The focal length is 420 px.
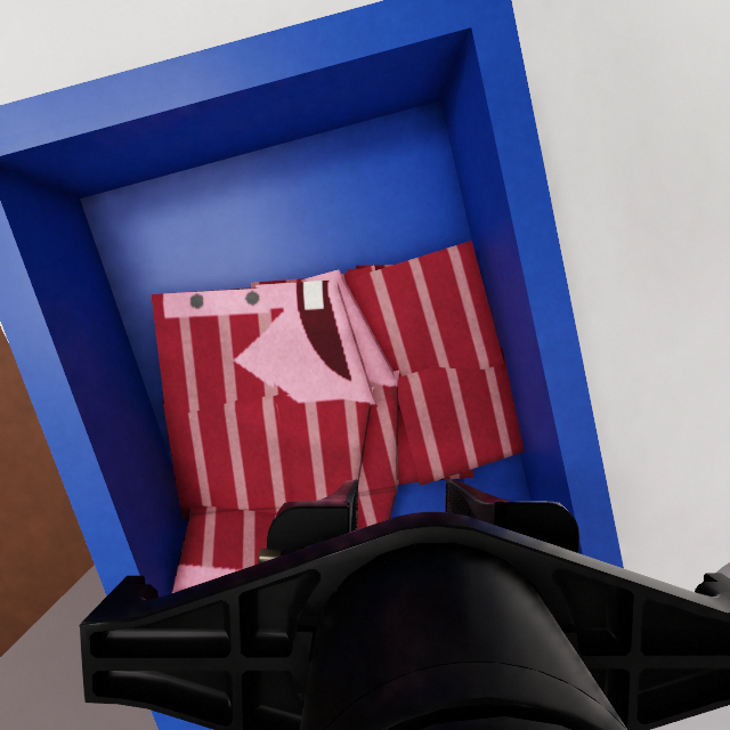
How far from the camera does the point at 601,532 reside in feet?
0.79

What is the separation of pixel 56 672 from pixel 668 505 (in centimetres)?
77.7

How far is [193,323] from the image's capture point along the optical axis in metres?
0.27

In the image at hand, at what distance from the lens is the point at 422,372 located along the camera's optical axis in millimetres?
278

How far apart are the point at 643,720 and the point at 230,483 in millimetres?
245

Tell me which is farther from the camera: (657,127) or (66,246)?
(657,127)

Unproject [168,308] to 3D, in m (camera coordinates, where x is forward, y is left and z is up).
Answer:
(0.271, 0.127, 0.037)

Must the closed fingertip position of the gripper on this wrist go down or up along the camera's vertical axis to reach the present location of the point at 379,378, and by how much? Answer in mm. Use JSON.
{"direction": "up", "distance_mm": 54}

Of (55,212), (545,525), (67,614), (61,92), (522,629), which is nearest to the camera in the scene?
(522,629)

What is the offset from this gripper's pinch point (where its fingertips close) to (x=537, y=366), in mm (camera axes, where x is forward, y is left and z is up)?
(46, -80, 62)

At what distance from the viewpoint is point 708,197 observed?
0.29 meters

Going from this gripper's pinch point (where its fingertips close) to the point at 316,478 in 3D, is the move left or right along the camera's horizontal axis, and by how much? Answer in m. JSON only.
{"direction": "left", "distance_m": 0.049}

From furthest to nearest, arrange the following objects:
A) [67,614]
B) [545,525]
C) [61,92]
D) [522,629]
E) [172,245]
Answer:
[67,614]
[172,245]
[61,92]
[545,525]
[522,629]

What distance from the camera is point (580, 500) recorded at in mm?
238

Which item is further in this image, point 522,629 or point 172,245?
point 172,245

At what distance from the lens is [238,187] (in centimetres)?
27.8

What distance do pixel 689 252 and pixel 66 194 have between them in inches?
16.56

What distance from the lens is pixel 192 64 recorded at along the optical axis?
202 mm

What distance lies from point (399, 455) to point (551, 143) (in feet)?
0.78

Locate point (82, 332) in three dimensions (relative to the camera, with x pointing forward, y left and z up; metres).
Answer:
(0.243, 0.164, 0.019)

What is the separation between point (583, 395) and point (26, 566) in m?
1.43

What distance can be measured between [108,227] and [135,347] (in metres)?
0.08

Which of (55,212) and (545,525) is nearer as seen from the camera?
(545,525)

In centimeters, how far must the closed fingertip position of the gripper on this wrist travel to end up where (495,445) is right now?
12.7

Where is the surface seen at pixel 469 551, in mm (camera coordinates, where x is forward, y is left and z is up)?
(93, -23, -41)

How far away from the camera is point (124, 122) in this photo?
205 mm

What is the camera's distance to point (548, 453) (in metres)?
0.25
